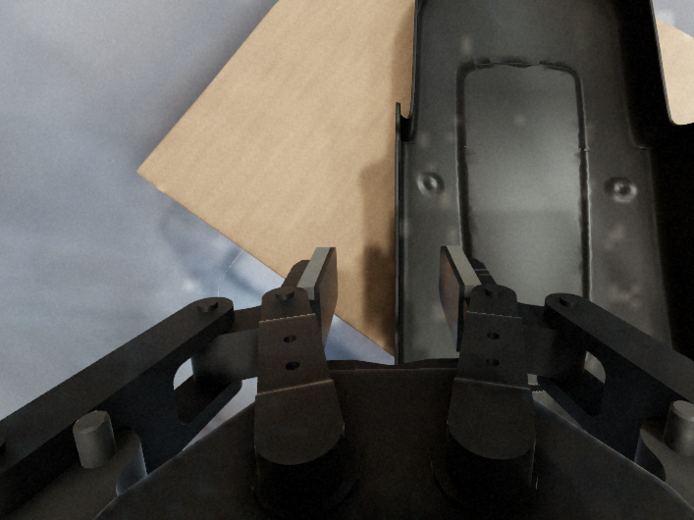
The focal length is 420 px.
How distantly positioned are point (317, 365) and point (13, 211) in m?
0.243

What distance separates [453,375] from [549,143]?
0.602ft

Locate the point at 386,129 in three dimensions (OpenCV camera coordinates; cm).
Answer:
(2.4, -7.7, 23.7)

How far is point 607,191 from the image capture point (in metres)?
0.209

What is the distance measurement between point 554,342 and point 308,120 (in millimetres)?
189

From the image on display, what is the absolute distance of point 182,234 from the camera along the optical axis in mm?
371

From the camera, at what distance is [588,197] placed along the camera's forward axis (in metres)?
0.212

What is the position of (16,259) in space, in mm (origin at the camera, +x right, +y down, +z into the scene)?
(-183, -3, 260)

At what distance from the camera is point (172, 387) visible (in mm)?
97

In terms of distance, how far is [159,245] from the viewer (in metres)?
0.357

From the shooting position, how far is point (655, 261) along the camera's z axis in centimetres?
19.6

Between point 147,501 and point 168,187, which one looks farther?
point 168,187

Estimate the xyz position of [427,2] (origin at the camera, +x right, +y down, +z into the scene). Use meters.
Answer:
(0.048, -0.153, 0.229)

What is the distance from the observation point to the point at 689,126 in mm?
175

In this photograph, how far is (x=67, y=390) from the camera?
0.281 feet

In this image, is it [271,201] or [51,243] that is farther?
[51,243]

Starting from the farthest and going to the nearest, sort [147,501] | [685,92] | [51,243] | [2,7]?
[51,243], [685,92], [2,7], [147,501]

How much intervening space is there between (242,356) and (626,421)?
0.292ft

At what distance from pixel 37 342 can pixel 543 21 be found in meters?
0.330

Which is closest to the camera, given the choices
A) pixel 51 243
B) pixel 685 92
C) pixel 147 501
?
pixel 147 501

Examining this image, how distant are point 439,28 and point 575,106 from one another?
9.1 centimetres

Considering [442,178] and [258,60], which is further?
[258,60]

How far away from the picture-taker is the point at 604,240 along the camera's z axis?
0.679ft
